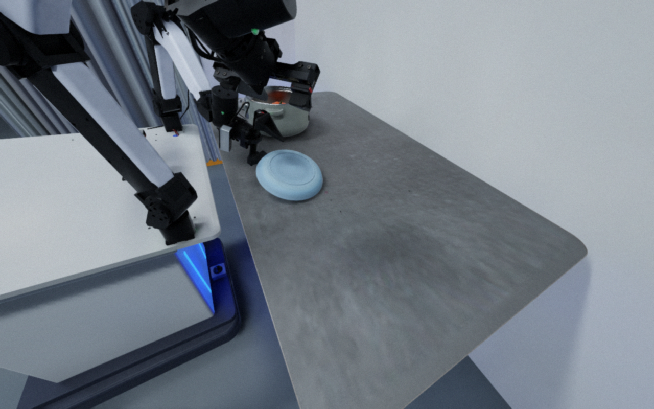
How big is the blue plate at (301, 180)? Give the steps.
Real size ~ 19.0 cm
Edge pixels: (256, 166), (322, 183)
Apparent size = sqrt((322 - 256)**2 + (183 - 166)**2) = 68 px
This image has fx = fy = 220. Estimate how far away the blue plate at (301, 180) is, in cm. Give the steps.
Depth = focal length * real size / apparent size = 220 * 19.0 / 68 = 61.5 cm
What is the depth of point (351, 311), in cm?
38.9
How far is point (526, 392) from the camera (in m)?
0.808
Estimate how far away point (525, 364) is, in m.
0.783
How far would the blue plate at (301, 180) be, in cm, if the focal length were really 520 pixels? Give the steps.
Depth = focal length * real size / apparent size = 520 * 19.0 / 68 = 145.3 cm
